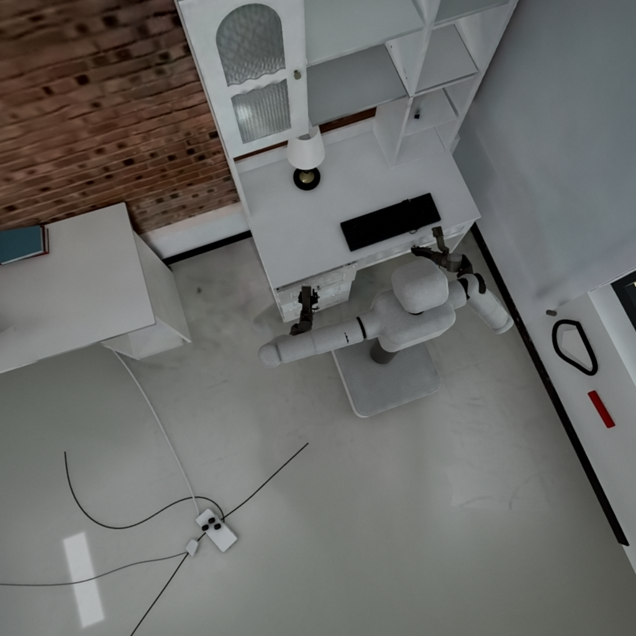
| camera depth of the white cabinet located at x=241, y=76 | 1.4 metres |
| the white power strip located at x=227, y=538 distance from viewpoint | 2.6 metres |
| point x=347, y=353 z-depth | 2.6 metres |
| depth at the table lamp located at x=305, y=161 | 2.0 metres |
| larger camera distance point x=357, y=45 or point x=309, y=162 | point x=309, y=162 |
| camera-to-black keyboard located at x=426, y=208 distance | 2.2 metres |
| straight-line distance point x=498, y=36 to point x=347, y=353 | 1.5 metres |
| depth difference (point x=584, y=466 farther than point x=413, y=35) | 1.1 metres |
